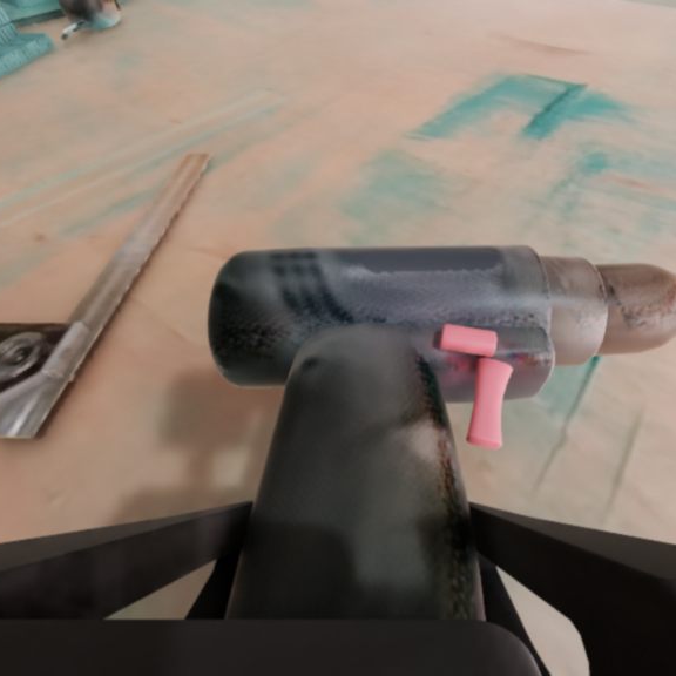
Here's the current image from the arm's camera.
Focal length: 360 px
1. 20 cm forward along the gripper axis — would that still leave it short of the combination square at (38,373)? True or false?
false
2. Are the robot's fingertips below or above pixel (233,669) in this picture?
above
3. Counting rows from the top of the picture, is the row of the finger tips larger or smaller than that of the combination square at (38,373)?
larger
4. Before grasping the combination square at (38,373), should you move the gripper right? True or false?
false
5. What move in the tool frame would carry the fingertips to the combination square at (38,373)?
left by 19.1 cm, up by 3.0 cm, forward by 10.3 cm
